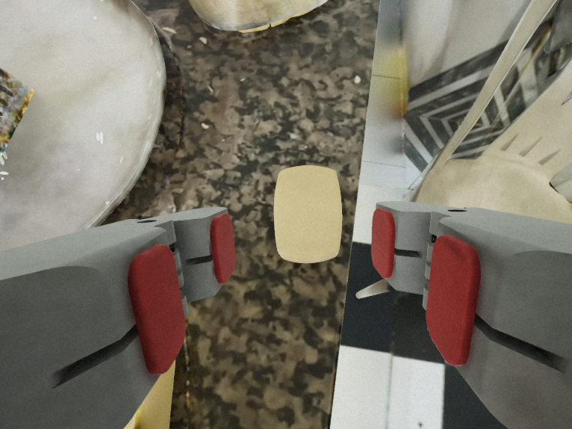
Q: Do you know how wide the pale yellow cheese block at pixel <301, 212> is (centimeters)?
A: roughly 5.2 cm
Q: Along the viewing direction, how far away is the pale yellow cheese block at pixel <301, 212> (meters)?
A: roughly 0.201 m
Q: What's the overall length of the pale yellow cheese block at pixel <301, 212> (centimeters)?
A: roughly 7.9 cm
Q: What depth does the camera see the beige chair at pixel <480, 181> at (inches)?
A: roughly 25.3 in
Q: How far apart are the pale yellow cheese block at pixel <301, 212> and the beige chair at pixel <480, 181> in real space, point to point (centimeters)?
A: roughly 63.4 cm
